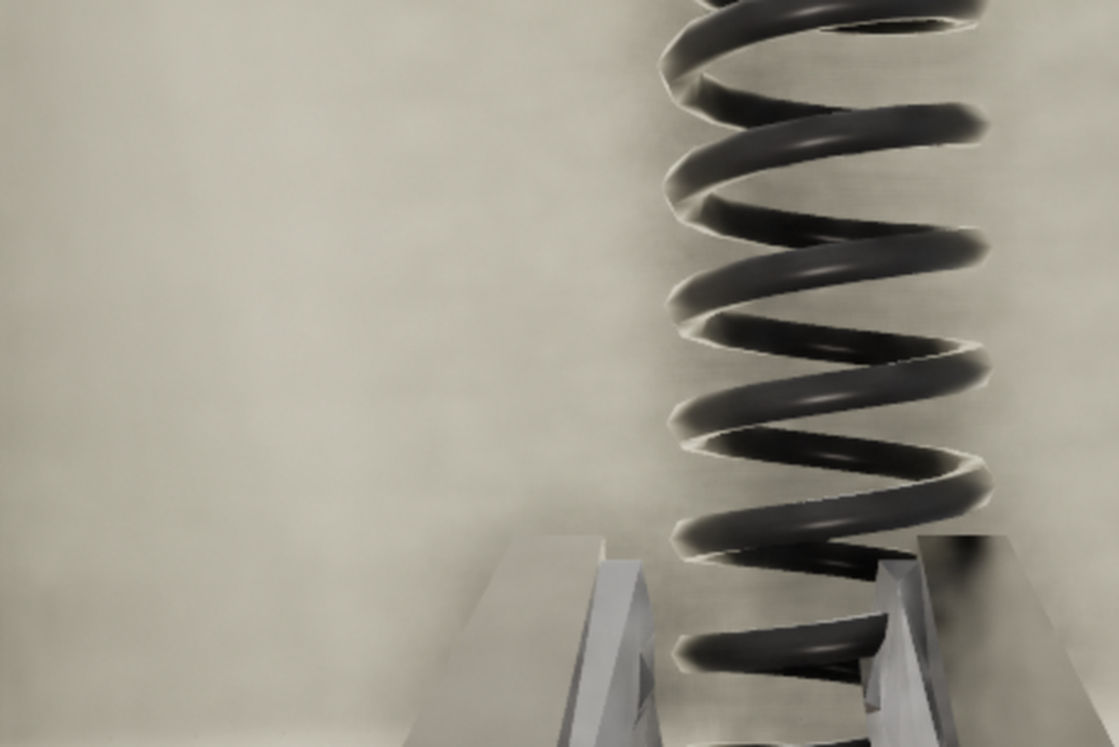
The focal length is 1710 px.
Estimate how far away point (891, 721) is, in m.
0.073
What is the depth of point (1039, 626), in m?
0.075
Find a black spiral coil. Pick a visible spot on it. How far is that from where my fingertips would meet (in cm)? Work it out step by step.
Where the fingertips would meet: at (760, 688), depth ≈ 8.6 cm
Black spiral coil: at (711, 37), depth ≈ 8.0 cm
Forward = object depth - fingertip depth = 8.0 - 8.6 = -0.6 cm
Right of the fingertips ≈ -0.2 cm
Down from the fingertips ≈ -3.1 cm
Distance = sqrt(forward^2 + right^2 + down^2) = sqrt((-0.6)^2 + (-0.2)^2 + (-3.1)^2) = 3.2 cm
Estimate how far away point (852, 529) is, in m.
0.079
